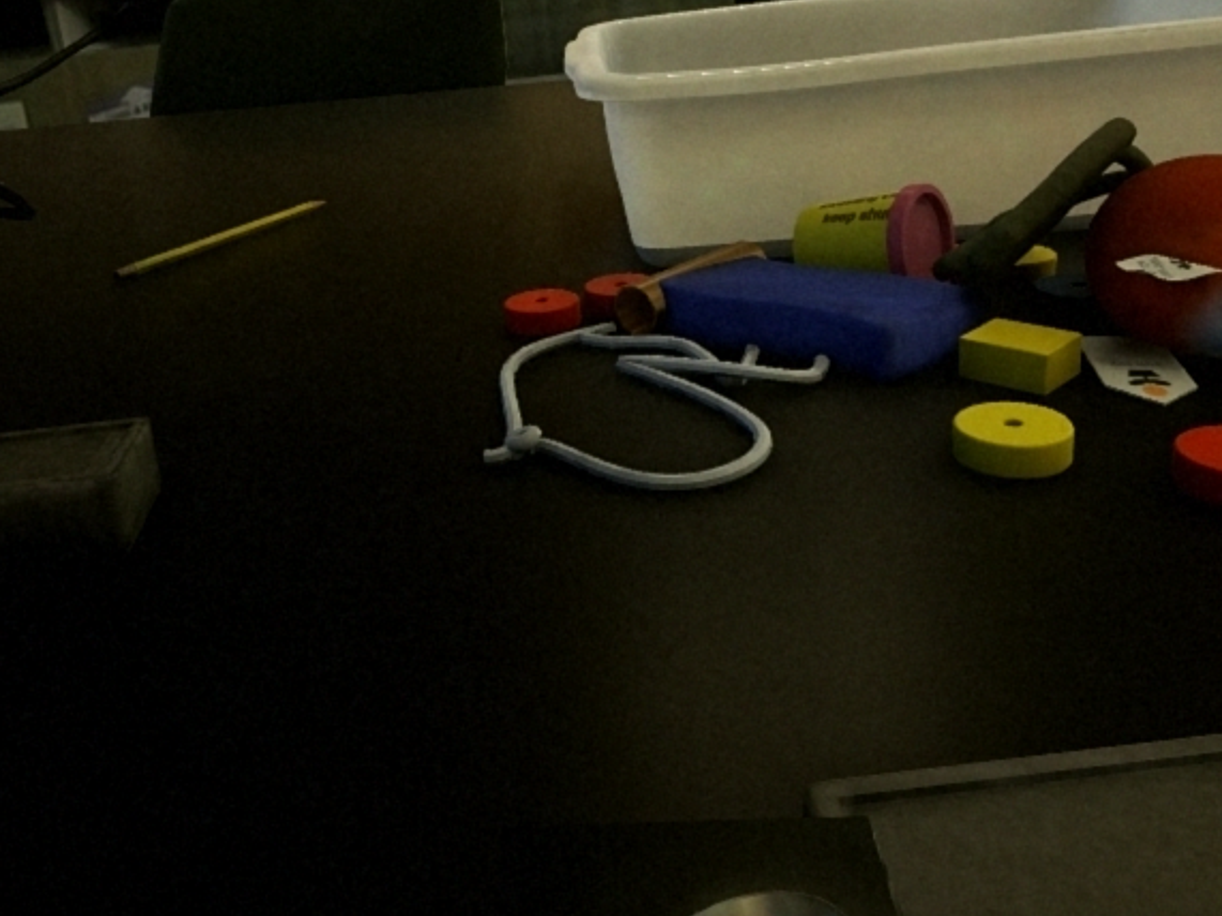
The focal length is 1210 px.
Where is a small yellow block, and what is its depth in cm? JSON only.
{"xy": [985, 358], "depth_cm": 42.7}
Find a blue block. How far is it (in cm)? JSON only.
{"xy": [880, 341], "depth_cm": 43.2}
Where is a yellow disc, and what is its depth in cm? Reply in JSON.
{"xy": [987, 450], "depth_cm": 36.1}
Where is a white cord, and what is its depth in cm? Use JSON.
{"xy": [527, 444], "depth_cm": 40.4}
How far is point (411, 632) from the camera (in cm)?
31.7
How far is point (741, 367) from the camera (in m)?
0.443
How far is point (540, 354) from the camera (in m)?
0.510
